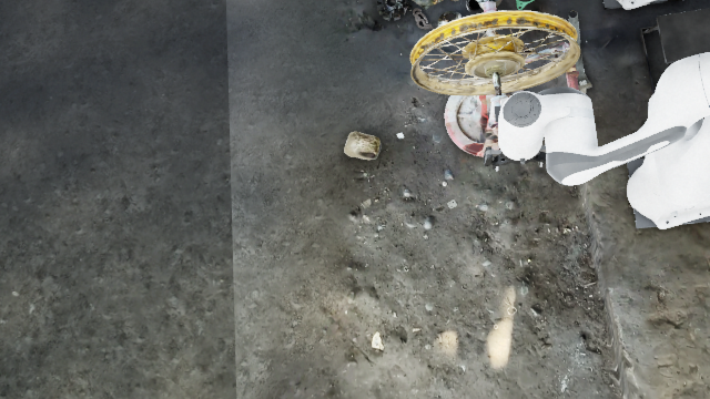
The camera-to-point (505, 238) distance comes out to 2.53 metres.
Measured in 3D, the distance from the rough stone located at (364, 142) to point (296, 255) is 0.33 metres.
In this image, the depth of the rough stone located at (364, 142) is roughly 2.60 metres.
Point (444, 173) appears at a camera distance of 2.60 metres.
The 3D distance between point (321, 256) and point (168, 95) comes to 0.63 metres.
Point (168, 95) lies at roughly 2.78 metres from the camera.
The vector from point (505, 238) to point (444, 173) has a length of 0.23 metres.
